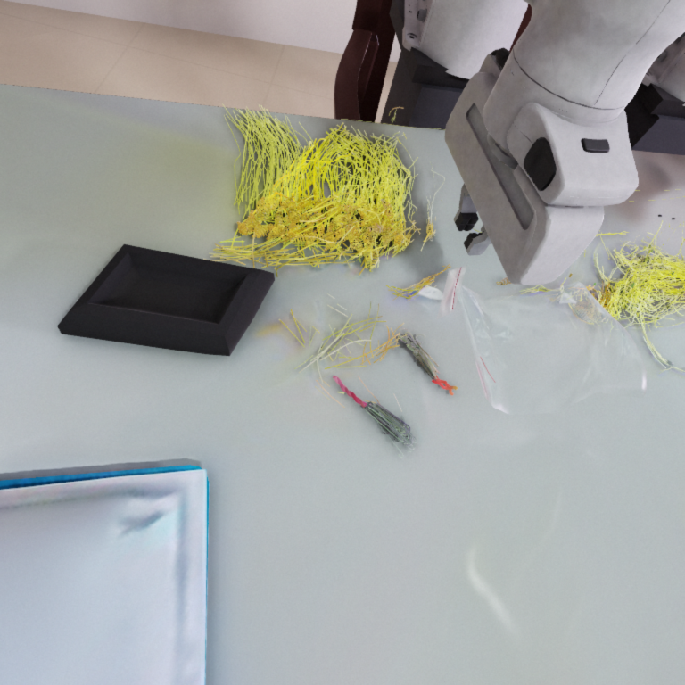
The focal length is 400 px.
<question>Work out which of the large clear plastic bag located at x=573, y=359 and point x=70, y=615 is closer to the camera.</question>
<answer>point x=70, y=615</answer>
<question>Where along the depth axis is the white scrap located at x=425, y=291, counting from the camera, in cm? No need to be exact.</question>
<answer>43</answer>
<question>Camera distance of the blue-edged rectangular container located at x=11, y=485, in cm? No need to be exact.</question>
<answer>27</answer>
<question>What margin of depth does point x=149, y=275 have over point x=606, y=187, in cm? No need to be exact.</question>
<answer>9</answer>
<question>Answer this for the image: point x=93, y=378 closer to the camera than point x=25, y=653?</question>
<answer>No</answer>
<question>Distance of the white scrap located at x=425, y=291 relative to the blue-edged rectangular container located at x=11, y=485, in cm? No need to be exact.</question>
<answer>38</answer>
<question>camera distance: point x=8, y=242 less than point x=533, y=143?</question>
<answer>No</answer>
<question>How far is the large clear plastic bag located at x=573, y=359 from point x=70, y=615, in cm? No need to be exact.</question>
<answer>45</answer>
